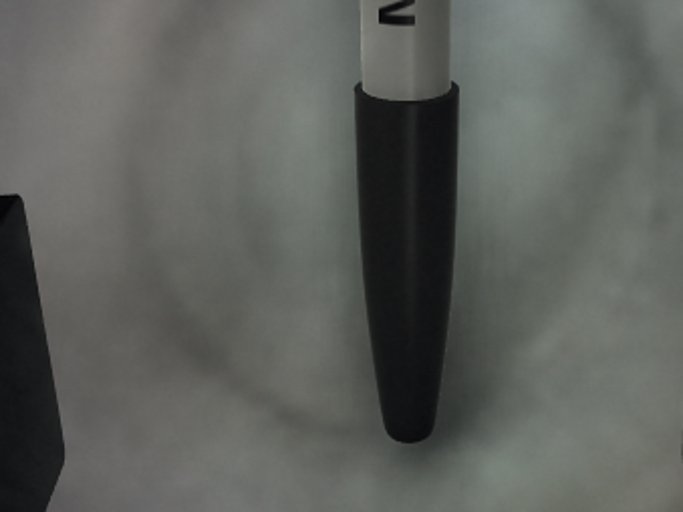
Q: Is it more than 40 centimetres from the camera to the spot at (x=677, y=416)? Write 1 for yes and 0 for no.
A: 0
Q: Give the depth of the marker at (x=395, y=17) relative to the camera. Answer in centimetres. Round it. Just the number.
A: 16
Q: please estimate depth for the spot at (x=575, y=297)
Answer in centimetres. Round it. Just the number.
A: 20
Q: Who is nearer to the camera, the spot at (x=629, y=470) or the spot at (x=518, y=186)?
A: spot at (x=629, y=470)
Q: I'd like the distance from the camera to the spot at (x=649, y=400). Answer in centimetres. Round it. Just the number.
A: 18
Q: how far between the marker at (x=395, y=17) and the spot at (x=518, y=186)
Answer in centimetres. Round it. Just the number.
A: 4
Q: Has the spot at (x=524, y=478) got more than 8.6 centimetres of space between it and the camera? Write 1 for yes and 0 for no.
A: 1
